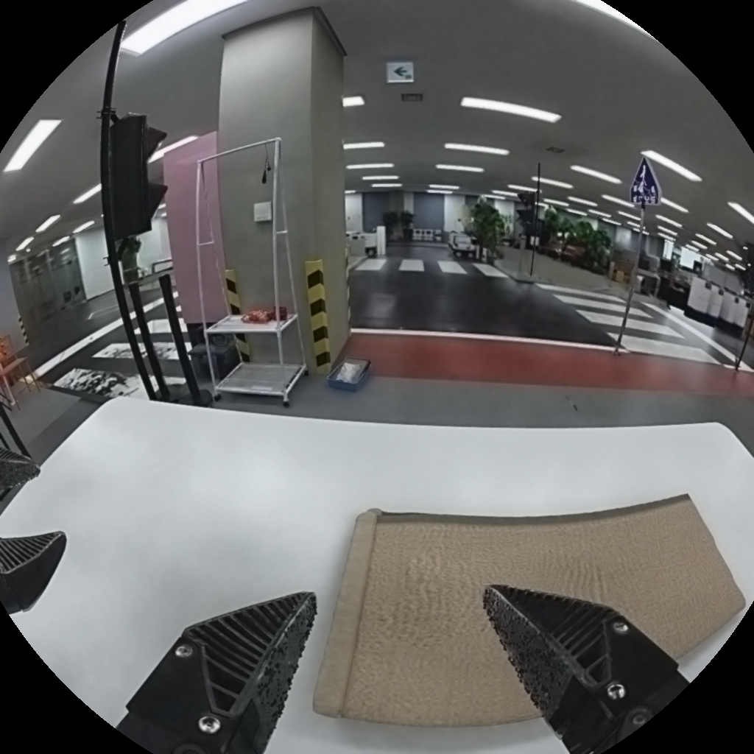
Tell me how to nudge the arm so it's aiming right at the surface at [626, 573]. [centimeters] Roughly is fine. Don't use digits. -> Right by twenty centimetres; down by seven centimetres.
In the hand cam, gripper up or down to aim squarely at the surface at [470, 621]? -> Down.
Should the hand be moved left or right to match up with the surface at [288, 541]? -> Left.
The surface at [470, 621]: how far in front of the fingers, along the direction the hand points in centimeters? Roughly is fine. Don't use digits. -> Four centimetres.
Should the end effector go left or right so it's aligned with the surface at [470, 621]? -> Right.
